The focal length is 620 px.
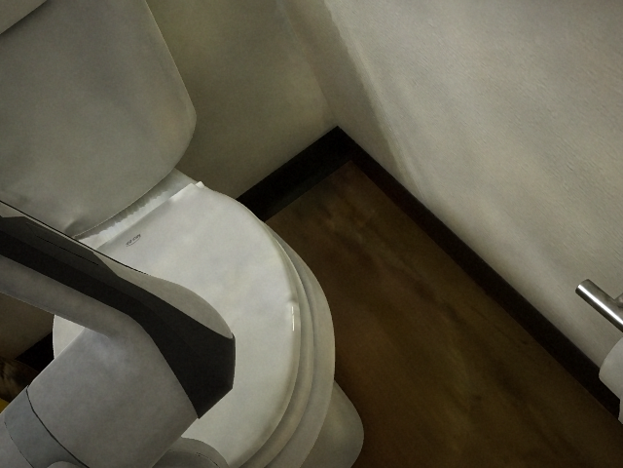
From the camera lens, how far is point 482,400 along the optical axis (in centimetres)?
108.9

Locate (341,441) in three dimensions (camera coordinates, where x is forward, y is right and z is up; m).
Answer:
(1.056, 0.051, -0.353)

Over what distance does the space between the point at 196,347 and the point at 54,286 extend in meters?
0.09

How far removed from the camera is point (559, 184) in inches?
26.63

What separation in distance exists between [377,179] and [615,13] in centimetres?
102.2

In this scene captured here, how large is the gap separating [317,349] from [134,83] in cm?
50.0

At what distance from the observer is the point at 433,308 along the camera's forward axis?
4.026 ft

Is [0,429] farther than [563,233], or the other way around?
[563,233]

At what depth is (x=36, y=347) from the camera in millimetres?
1431

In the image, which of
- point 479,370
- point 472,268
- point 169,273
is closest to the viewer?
point 169,273

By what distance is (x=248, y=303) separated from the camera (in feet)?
2.59

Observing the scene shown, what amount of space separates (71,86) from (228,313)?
41.2cm

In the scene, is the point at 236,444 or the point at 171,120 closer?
the point at 236,444

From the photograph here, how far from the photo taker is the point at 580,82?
0.52 meters

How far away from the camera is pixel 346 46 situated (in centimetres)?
102.6

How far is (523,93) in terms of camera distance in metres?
0.62

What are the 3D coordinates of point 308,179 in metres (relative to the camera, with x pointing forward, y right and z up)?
(1.531, -0.008, 0.134)

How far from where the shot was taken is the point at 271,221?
1.53 meters

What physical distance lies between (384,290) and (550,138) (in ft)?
2.31

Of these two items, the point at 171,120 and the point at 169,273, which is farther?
the point at 171,120

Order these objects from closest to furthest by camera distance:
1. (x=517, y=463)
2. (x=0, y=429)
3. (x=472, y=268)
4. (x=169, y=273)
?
(x=0, y=429) < (x=169, y=273) < (x=517, y=463) < (x=472, y=268)

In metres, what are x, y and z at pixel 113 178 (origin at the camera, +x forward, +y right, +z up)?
(1.006, -0.322, 0.090)

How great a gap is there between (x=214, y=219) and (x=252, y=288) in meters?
0.15
